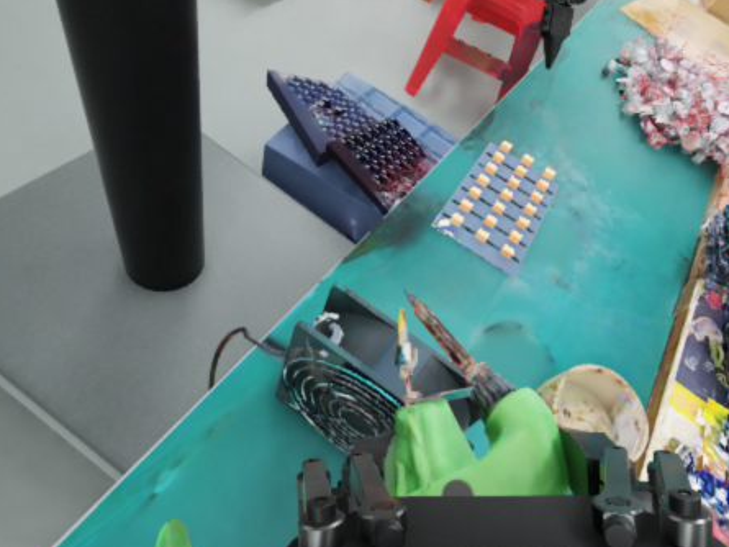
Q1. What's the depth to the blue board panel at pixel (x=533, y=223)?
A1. Depth: 21.3 inches.

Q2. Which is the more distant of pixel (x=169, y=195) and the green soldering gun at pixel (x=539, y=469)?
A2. That would be pixel (x=169, y=195).

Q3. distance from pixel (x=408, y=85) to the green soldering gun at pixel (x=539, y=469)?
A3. approx 69.4 inches

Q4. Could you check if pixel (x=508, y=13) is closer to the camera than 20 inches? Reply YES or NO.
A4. NO.

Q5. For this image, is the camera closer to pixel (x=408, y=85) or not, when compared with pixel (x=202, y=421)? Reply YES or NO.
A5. NO.

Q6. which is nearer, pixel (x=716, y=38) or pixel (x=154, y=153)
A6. Pixel (x=154, y=153).

